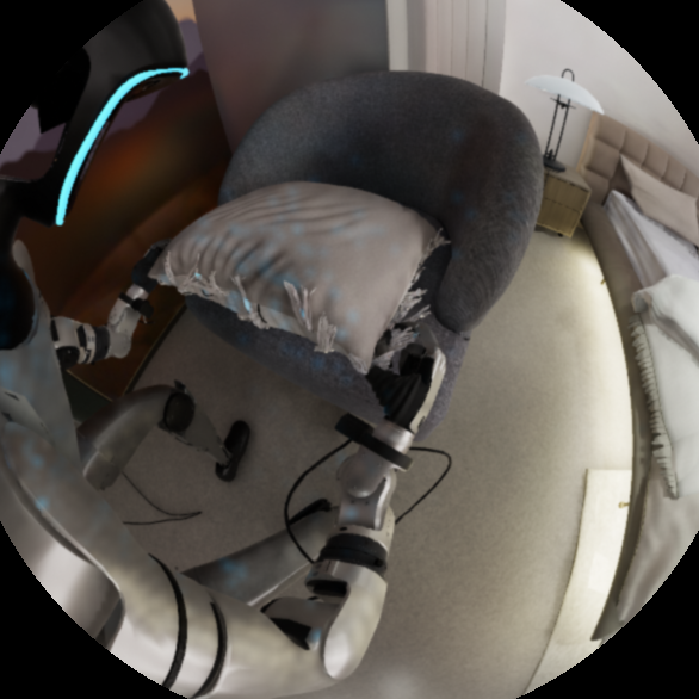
Camera distance of the fringed cushion @ x=316, y=247?
About 29.8 cm from the camera.
Depth estimate for the table lamp @ x=550, y=164, please.
About 97.7 cm from the camera.
Is it the surface at x=264, y=585 or the surface at x=557, y=366 that's closer to the camera?
It's the surface at x=264, y=585.
Let me know the depth of the surface at x=402, y=227.
About 36.3 cm from the camera.
Camera-wise, the surface at x=297, y=68 or the surface at x=530, y=195, which is closer?
The surface at x=530, y=195 is closer to the camera.
Work out how far the surface at x=333, y=121 is from the camera's viewpoint.
Approximately 57.0 cm.
Calculate the distance from the surface at x=557, y=366 to the fringed cushion @ x=316, y=247.
approx 101.0 cm
Quick sanity check: the surface at x=325, y=130 more than 100 cm out from the camera? Answer yes or no.
No.
